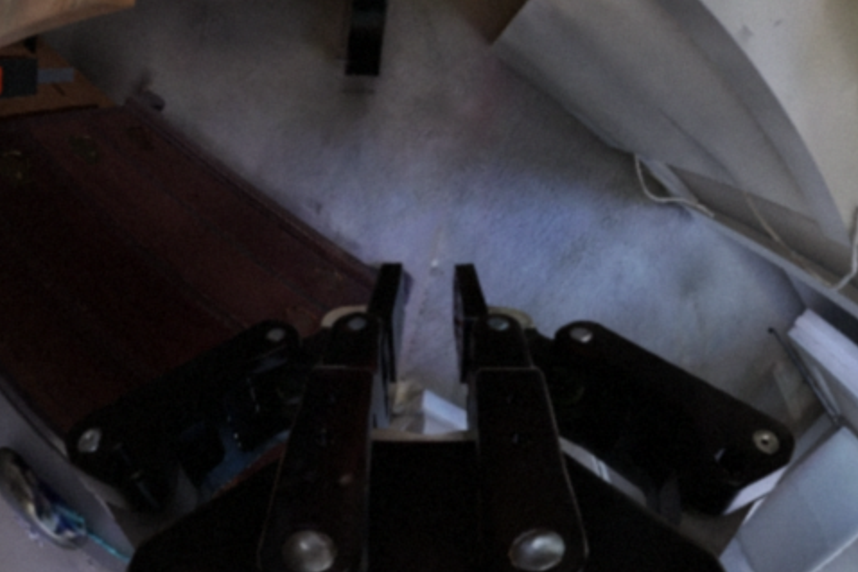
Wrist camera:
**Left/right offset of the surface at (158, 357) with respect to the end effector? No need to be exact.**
Left by 13 inches

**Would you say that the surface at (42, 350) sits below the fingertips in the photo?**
Yes

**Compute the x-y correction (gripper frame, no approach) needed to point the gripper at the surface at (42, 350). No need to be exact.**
Left by 16 inches and down by 5 inches

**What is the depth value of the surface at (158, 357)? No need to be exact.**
Around 15 inches

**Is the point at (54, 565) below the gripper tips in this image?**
Yes

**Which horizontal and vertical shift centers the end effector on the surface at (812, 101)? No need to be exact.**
Right by 11 inches and up by 4 inches

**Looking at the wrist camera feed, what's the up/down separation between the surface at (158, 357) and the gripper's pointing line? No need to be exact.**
Down by 8 inches

